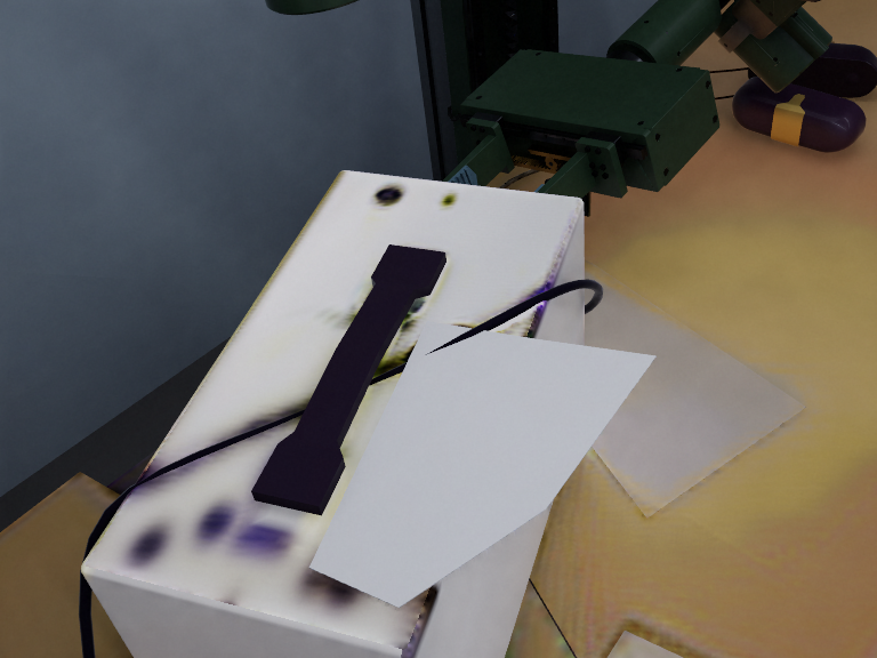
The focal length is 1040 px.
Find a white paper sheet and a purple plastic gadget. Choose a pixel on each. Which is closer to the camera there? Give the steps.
White paper sheet: pixel (474, 442), depth: about 41.6 cm
Purple plastic gadget: pixel (809, 109), depth: about 78.9 cm
Depths: 41.6 < 78.9
Answer: white paper sheet
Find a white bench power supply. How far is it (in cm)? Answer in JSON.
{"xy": [224, 552], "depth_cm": 39.2}
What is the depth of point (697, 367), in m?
0.653
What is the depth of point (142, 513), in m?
0.409
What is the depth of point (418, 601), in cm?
36.8
